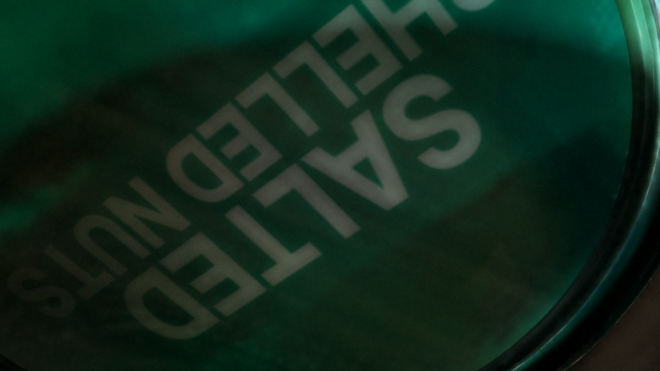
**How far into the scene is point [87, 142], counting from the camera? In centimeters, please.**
Approximately 7.2 cm.

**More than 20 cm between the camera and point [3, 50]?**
No.

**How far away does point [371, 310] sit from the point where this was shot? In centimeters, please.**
Approximately 8.4 cm.

